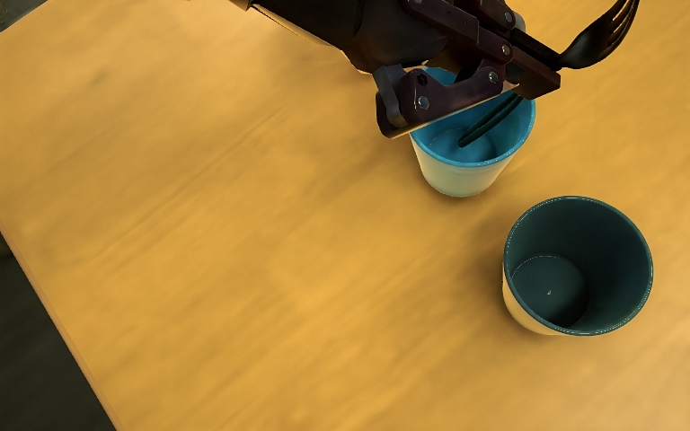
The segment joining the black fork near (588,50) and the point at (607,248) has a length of 12.8 cm.
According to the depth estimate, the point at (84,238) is 45.4 cm from the camera.
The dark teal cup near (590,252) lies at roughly 37.6 cm from the camera.
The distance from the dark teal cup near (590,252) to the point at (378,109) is 19.1 cm.
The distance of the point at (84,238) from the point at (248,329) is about 14.9 cm.
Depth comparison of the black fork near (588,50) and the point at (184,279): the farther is the point at (184,279).
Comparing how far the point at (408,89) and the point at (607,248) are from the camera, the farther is the point at (607,248).
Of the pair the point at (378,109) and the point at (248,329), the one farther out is the point at (248,329).
